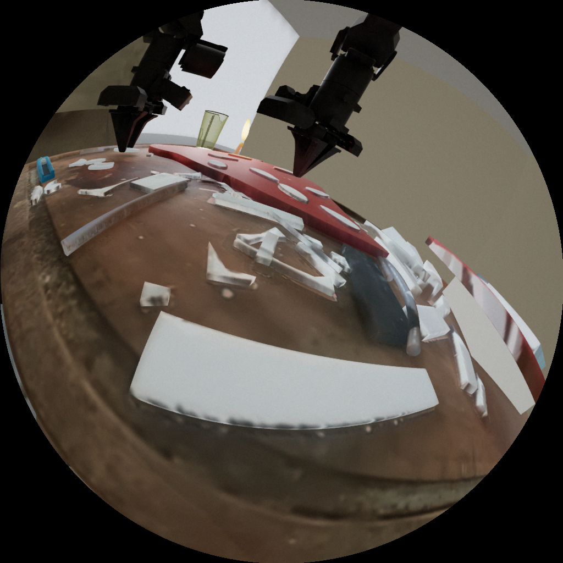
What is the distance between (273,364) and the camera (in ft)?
0.204

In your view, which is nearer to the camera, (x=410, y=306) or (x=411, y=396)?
(x=411, y=396)

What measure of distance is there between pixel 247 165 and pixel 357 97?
0.213 metres

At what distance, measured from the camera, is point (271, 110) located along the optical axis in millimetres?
154

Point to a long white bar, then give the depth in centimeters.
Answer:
(184, 353), 5.2 centimeters

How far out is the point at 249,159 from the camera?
35.1 centimetres

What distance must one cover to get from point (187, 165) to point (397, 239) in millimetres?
382

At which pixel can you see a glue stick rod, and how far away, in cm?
[92,228], 6.5 cm

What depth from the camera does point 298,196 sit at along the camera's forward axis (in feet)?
0.738

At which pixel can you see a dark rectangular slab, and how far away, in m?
(370,296), 0.124 m

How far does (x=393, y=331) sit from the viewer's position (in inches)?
4.07

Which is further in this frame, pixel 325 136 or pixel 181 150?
pixel 181 150

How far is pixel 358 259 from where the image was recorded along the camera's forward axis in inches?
6.66

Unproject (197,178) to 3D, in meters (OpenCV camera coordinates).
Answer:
(-0.101, -0.123, 0.195)

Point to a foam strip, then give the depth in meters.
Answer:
(477,376), 0.107 meters

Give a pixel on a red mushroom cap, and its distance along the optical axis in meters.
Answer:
(258, 174), 0.255 meters

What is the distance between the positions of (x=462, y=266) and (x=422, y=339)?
0.105 metres

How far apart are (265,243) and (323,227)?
10.8 cm

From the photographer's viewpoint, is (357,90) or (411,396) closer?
(411,396)

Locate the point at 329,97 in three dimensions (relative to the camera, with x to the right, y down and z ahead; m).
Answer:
(0.060, -0.231, 0.160)

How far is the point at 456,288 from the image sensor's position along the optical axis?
269 mm

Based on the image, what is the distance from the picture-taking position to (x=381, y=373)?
77 mm
